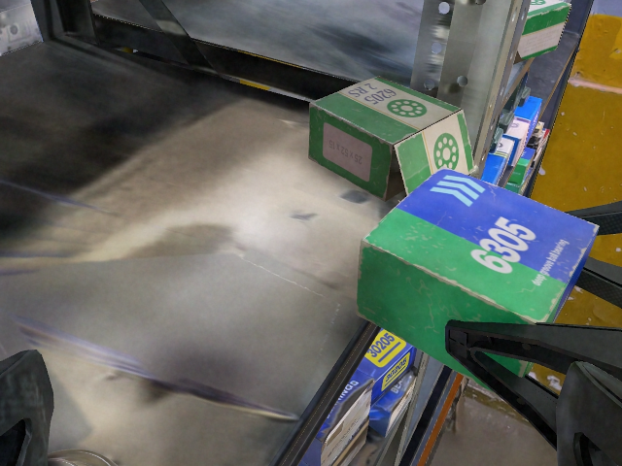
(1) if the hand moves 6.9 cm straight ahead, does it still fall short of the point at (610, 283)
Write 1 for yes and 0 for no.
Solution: 1
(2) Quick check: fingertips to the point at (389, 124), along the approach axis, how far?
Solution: 22.7 cm
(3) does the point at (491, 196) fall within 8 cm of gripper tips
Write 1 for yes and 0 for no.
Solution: 0
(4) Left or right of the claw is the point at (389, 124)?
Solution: right
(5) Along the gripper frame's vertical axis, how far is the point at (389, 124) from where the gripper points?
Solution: down: 2.0 cm
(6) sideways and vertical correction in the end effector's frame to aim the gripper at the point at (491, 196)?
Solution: right: 7.4 cm, down: 1.9 cm
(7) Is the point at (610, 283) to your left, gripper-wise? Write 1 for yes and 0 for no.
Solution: 0
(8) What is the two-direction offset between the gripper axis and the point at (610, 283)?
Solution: right: 12.3 cm, down: 5.0 cm
